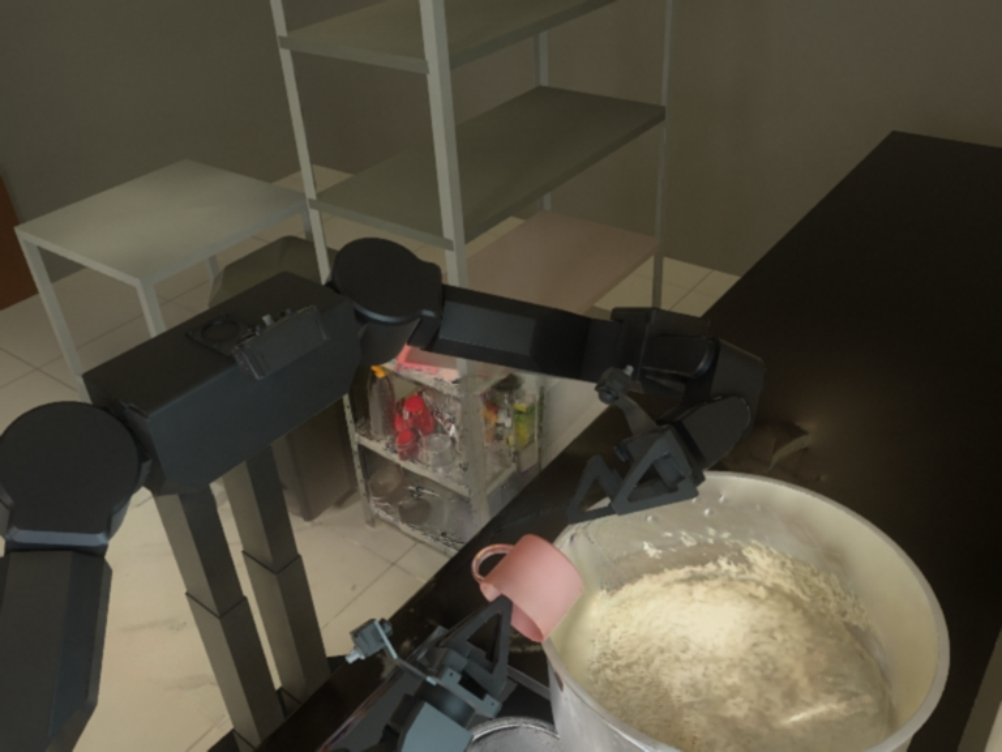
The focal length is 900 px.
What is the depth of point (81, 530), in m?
0.777
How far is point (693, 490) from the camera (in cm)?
83.7
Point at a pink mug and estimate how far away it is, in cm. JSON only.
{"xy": [551, 576], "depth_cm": 80.4}
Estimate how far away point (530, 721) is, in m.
1.049
